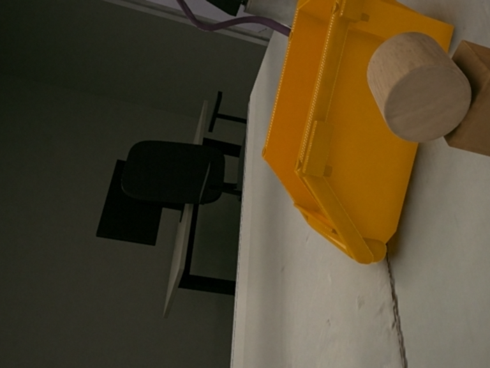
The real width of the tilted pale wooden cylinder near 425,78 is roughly 3 centimeters.
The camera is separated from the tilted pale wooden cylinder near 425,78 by 16 centimeters.
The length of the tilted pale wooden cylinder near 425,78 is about 4 centimeters.
